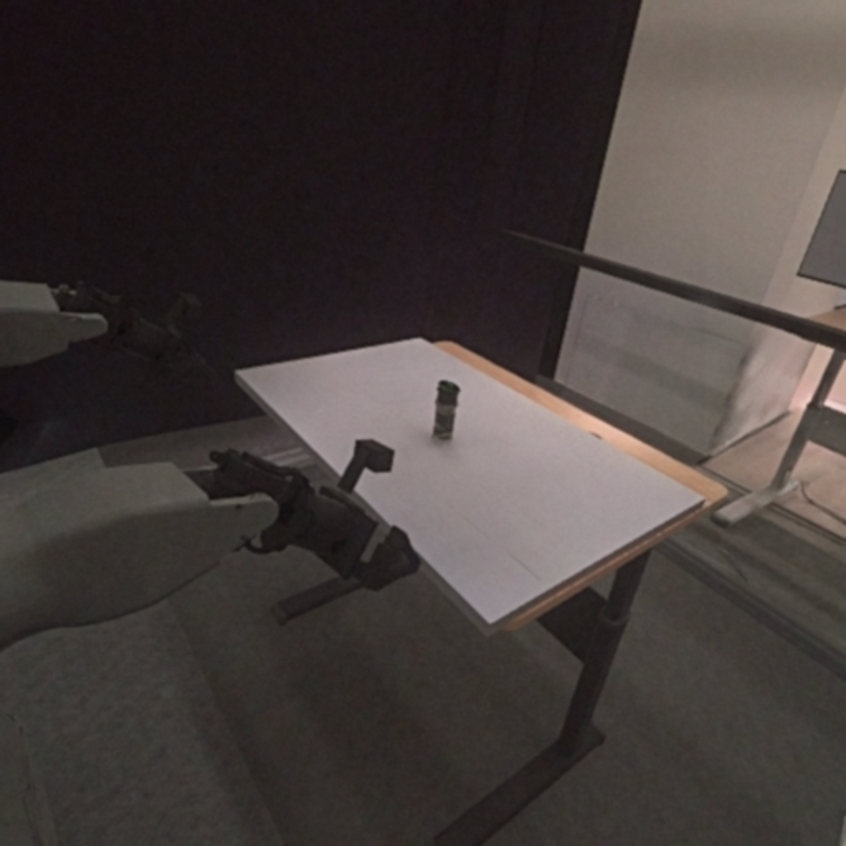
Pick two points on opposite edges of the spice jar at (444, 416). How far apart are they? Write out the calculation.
Physical size ≈ 11.4 cm
Edges: (441, 442), (449, 381)
Apparent size = √((449 - 441)² + (442 - 381)²) = 62 px
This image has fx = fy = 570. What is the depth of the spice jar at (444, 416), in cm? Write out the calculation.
Distance = focal length × physical size / apparent size = 570 × 11.4 / 62 = 104.8 cm
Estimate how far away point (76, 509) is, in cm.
41.7
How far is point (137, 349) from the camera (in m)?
0.929
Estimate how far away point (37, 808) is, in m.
0.902
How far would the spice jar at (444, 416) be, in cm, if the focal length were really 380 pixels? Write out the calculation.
Distance = focal length × physical size / apparent size = 380 × 11.4 / 62 = 69.9 cm
